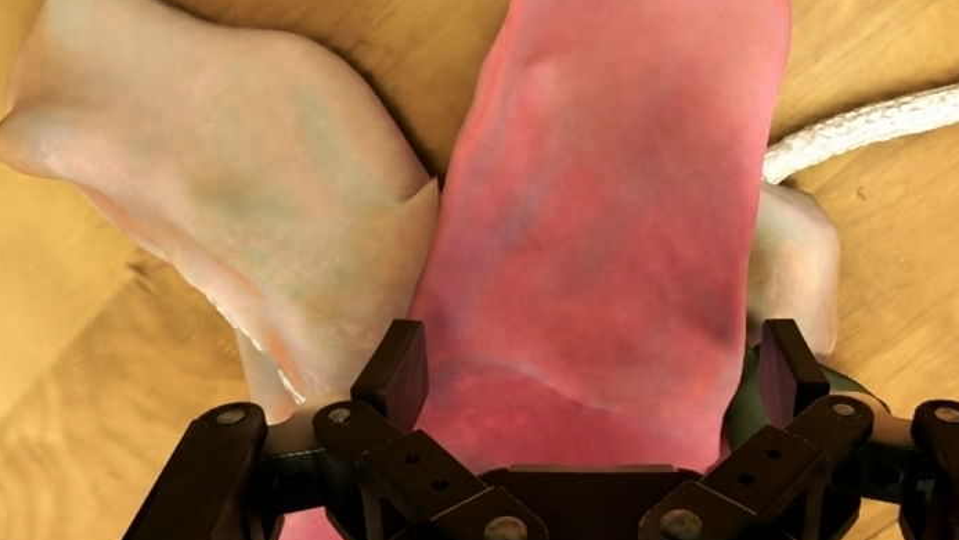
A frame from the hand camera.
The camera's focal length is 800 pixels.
In the wrist cam, what up/down offset separates the end effector's pointing axis from the white rope @ x=848, y=135? Tell me briefly.
=> 3.4 cm up relative to the gripper axis.
In the wrist cam, what up/down offset separates the end effector's pointing axis from the spot at x=166, y=7? Tell me briefly.
=> 7.6 cm up relative to the gripper axis.
In the wrist cam, what up/down offset separates the end effector's pointing axis from the spot at x=760, y=24? Tell me briefly.
=> 7.5 cm up relative to the gripper axis.
If the gripper were to line up with the spot at x=166, y=7, would it shift left or right? Tell me briefly.
=> It's left for the spot at x=166, y=7.
Could you work out how far sideways the hand needs to shift to line up with the white rope @ x=848, y=135? Tell me briefly.
=> Estimate: 8.8 cm to the right.
How far away along the pointing direction is the white rope @ x=848, y=135 from the gripper fingertips? Tell me briefly.
=> I'd say 7.6 cm.
